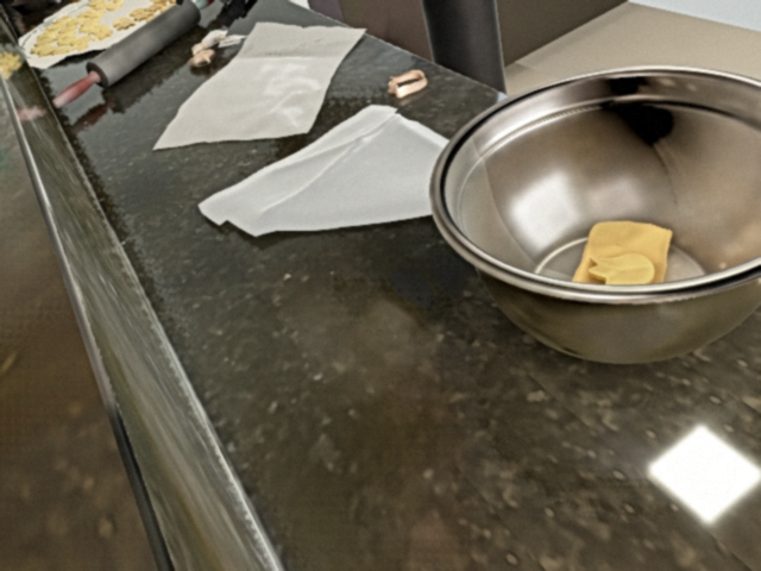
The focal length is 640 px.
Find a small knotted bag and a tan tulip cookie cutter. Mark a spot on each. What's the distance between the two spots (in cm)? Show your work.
Small knotted bag: pixel (208, 56), depth: about 108.1 cm
Tan tulip cookie cutter: pixel (406, 89), depth: about 83.6 cm
Difference in the image plane: about 34.9 cm
Depth difference = 108.1 - 83.6 = 24.5 cm
Distance = sqrt(difference in the image plane^2 + depth difference^2) = sqrt(34.9^2 + 24.5^2) = 42.6 cm
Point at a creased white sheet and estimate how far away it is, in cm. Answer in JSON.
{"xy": [372, 156], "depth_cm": 73.0}
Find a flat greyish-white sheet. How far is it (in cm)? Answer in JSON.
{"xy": [228, 105], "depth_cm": 94.7}
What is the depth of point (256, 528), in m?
0.435
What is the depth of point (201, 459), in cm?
37.9
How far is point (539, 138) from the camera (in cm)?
53.2
